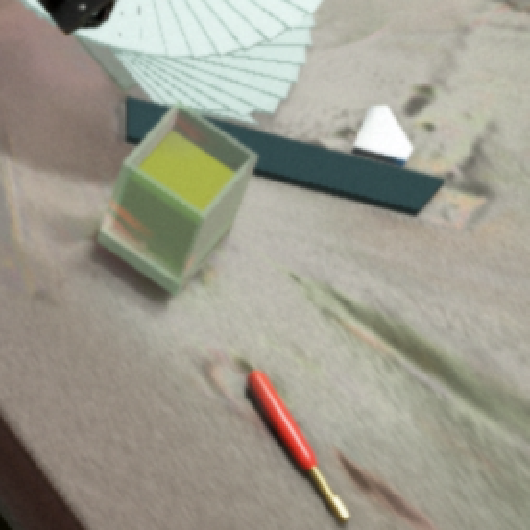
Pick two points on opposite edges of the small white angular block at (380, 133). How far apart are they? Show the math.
True span ≈ 4.4 cm
Edges: (361, 127), (408, 142)
Apparent span = √((408 − 361)² + (142 − 127)²) = 49 px
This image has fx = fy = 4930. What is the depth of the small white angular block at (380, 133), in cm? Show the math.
Distance = focal length × true span / apparent span = 4930 × 4.4 / 49 = 442.7 cm
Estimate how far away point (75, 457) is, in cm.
411.1
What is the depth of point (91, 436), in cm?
412.4
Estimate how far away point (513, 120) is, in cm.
437.0
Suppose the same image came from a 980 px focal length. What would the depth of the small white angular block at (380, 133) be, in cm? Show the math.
Distance = focal length × true span / apparent span = 980 × 4.4 / 49 = 88.0 cm
